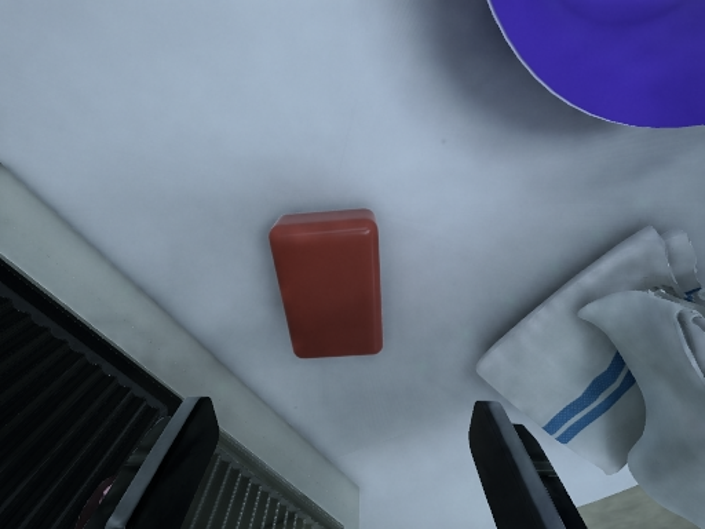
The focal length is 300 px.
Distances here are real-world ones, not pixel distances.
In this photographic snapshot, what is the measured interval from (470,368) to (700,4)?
0.828 feet

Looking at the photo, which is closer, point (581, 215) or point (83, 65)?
point (83, 65)

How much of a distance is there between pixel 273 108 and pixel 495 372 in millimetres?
234

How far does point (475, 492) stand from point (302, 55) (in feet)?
1.46

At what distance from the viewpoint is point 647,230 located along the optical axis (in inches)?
7.53

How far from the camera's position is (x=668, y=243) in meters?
0.18

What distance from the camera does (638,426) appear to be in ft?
0.79

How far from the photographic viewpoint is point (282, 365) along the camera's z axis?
262 mm

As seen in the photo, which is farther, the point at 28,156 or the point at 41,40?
the point at 28,156

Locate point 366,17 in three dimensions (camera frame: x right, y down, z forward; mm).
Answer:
(7, -127, 156)

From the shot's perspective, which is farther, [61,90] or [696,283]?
[696,283]

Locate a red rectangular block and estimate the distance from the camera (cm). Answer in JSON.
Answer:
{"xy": [324, 269], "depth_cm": 18.0}

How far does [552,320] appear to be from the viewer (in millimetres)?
213

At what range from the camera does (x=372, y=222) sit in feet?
0.57

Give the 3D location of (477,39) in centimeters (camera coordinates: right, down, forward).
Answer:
(6.5, -11.8, 16.0)

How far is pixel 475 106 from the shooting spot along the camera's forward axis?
17.4 centimetres

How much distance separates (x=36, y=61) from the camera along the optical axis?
0.17 metres

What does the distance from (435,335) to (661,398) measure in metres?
0.14
